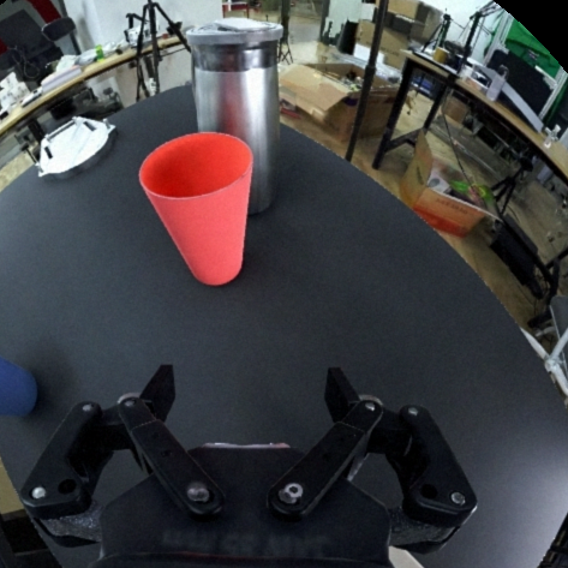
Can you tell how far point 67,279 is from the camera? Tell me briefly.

Roughly 29.2 centimetres from the viewpoint.

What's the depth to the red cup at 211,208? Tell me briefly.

Maybe 18.6 centimetres.

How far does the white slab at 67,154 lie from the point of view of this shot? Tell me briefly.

Depth: 40.0 centimetres.

